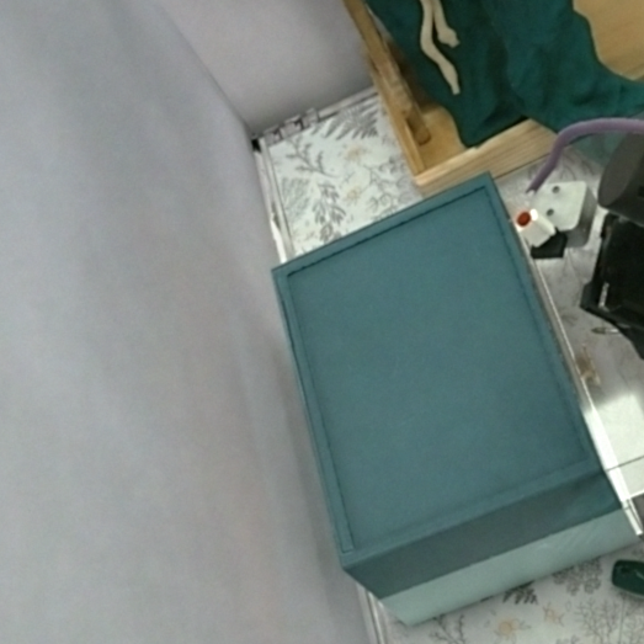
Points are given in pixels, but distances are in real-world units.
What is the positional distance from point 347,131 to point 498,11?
29.3 centimetres

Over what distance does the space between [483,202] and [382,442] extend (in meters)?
0.25

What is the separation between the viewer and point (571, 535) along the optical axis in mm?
1006

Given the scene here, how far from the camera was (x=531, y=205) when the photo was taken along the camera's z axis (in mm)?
853

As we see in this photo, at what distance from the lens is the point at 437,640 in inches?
42.42

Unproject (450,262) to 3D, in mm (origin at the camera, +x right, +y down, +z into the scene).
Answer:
(117, -53, 1085)

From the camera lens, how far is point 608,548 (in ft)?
3.43

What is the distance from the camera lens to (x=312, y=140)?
146.2cm

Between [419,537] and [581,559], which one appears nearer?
[419,537]

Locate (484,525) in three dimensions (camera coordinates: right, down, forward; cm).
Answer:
(13.3, 16.6, 95.5)

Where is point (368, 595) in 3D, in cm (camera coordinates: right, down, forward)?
(4.6, 27.0, 115.2)

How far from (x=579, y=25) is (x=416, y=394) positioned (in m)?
0.45

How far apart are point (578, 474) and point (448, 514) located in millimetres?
110

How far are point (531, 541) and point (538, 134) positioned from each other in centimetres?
47.2

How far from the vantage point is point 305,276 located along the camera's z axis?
1.15 meters

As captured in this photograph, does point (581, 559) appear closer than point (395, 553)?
No

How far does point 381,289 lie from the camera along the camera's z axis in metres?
1.10

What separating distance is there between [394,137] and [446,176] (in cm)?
15.0

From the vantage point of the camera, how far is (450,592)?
1052 millimetres

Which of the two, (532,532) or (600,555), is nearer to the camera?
(532,532)

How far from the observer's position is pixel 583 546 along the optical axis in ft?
3.38
